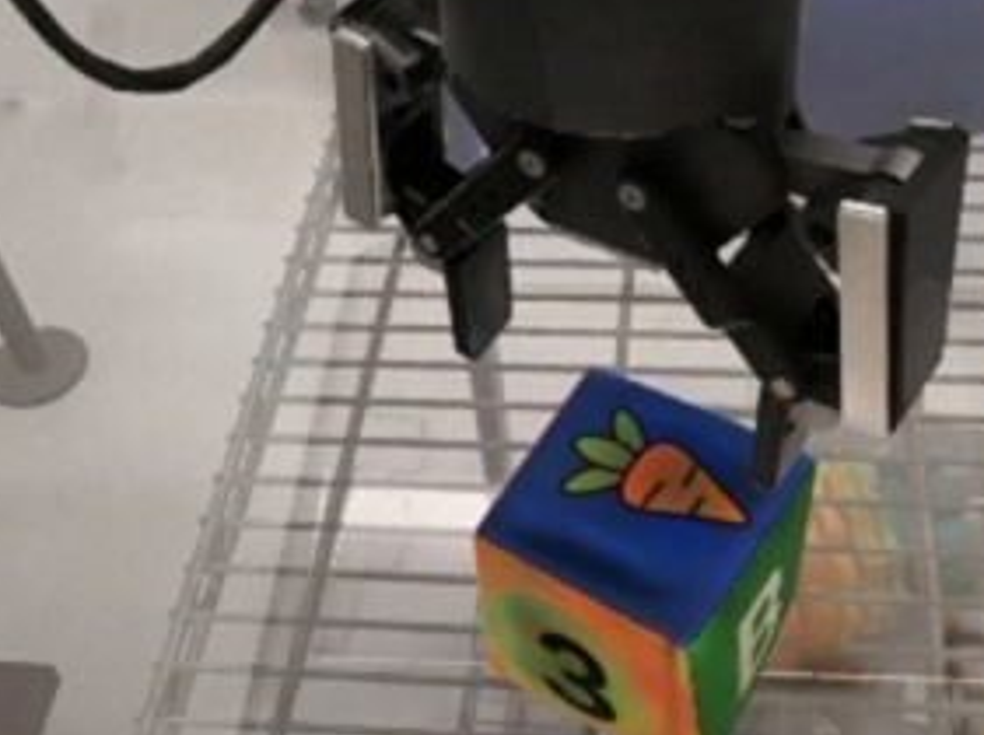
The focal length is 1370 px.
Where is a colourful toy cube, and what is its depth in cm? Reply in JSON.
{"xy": [660, 561], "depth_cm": 37.8}
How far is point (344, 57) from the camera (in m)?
0.31
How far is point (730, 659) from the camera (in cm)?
39.0
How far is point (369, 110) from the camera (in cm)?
32.3
